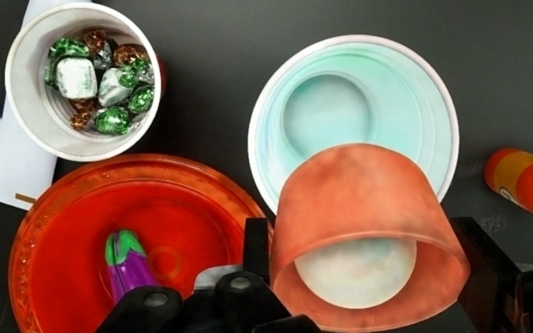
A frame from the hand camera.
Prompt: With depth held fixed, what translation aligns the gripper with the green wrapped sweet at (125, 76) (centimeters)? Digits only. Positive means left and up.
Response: [10.3, 3.3]

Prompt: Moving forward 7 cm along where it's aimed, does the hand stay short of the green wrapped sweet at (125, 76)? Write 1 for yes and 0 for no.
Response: 1

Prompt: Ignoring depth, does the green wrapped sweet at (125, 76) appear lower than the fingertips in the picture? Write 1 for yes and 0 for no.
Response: 0

